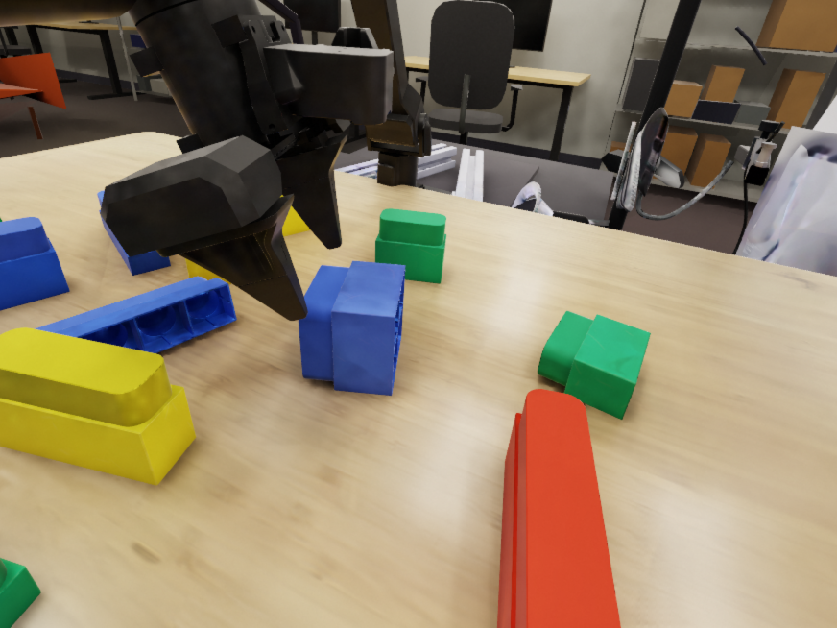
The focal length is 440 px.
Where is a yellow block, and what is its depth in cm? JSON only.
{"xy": [88, 380], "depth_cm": 20.4}
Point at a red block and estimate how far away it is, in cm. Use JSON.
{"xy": [581, 592], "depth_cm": 14.1}
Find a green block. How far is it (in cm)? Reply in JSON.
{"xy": [595, 369], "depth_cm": 27.8}
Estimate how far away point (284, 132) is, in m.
0.272
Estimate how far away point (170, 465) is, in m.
0.231
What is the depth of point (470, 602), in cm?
18.8
